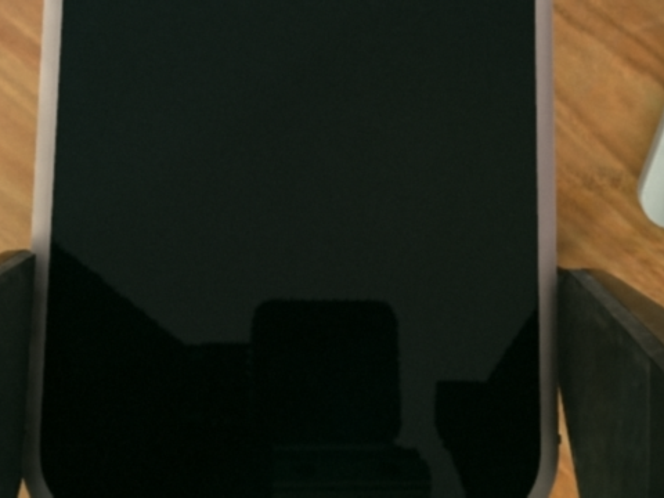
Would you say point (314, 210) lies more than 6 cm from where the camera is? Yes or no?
Yes
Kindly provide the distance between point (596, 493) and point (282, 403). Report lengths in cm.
Approx. 4.3 cm
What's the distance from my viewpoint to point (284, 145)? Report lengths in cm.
Approx. 14.3 cm
